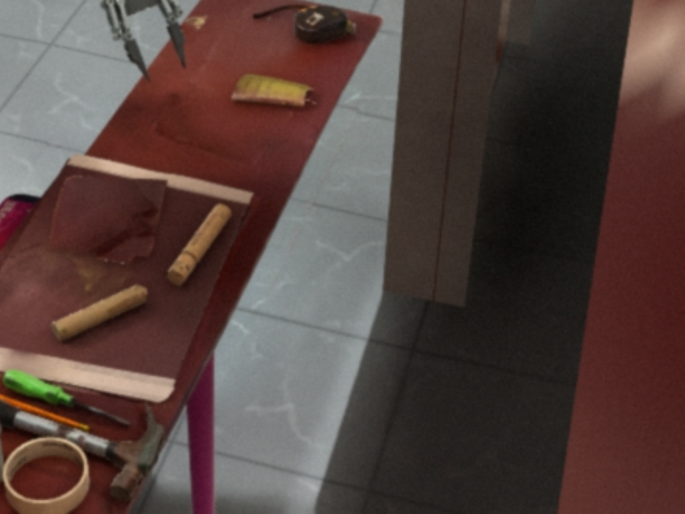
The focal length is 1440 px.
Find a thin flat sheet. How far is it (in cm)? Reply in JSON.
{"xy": [79, 221], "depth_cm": 185.9}
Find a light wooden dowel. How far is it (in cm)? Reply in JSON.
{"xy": [208, 236], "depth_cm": 180.9}
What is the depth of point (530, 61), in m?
3.42
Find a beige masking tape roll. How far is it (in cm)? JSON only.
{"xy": [25, 508], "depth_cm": 148.6}
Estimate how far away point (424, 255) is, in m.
2.70
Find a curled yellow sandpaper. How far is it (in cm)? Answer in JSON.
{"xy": [291, 92], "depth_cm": 208.3}
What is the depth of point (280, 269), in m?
2.83
